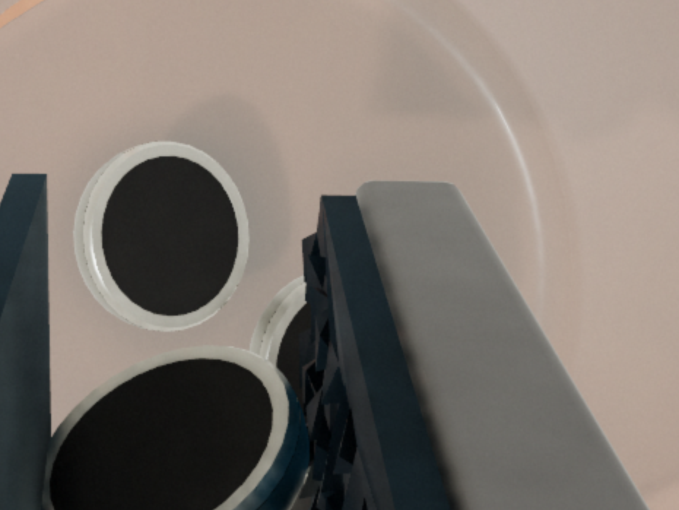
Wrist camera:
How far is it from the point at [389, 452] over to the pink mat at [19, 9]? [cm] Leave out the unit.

9.5

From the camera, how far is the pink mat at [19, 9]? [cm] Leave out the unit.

14.6

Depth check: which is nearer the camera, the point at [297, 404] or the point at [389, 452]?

point at [389, 452]

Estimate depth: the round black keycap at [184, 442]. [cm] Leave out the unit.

9.2

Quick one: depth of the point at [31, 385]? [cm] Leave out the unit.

8.4

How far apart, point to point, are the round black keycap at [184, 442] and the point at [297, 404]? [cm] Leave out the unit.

0.7

